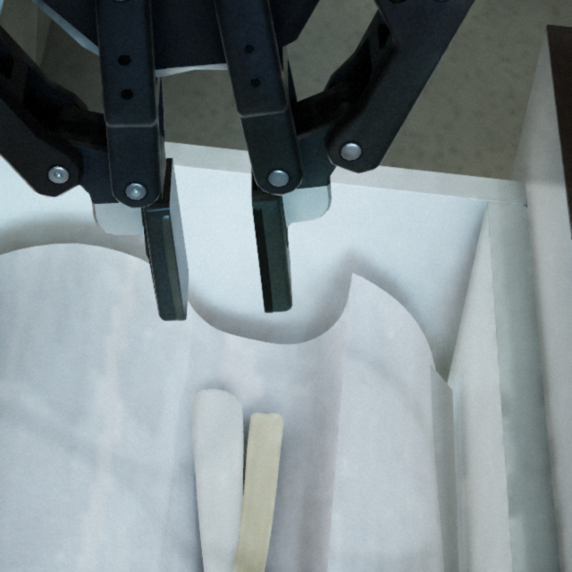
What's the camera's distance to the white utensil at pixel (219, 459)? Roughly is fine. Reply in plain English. The white utensil at pixel (219, 459) sits 0.65 metres from the camera.
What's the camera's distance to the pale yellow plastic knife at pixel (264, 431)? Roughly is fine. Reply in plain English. The pale yellow plastic knife at pixel (264, 431) sits 0.67 metres from the camera.
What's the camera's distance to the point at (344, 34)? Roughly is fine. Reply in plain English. The point at (344, 34) sits 1.90 metres from the camera.
